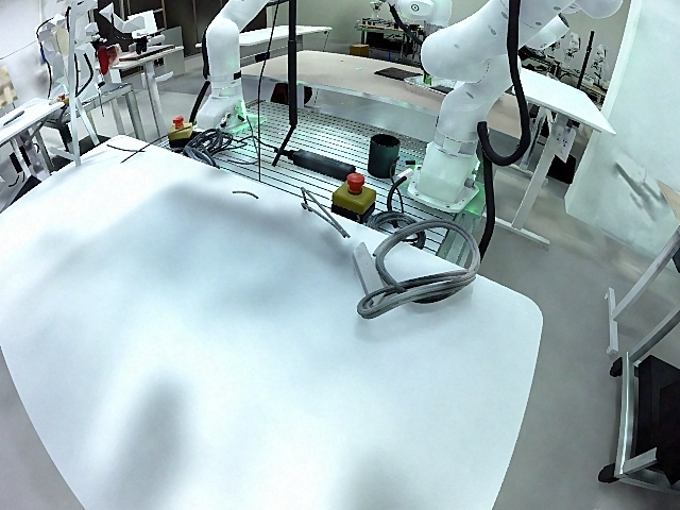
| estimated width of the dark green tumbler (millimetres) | 75 |
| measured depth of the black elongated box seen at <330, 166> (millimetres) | 817 |
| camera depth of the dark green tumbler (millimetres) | 852 |
